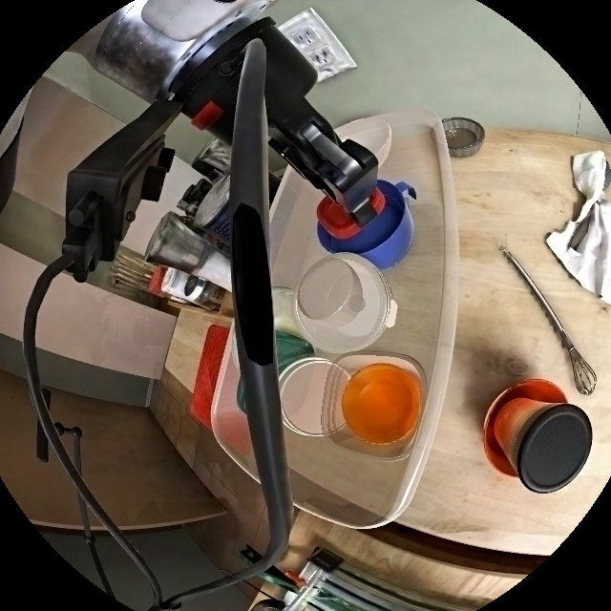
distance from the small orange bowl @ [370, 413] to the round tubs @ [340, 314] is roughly 10.6 centimeters
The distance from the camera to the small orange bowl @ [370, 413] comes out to 21.3 centimeters.
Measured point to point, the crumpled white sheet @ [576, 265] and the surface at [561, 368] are 10.2 centimeters apart.
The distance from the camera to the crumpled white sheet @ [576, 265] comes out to 12.6 centimeters.
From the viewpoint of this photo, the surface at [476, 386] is 17.5 centimeters away.
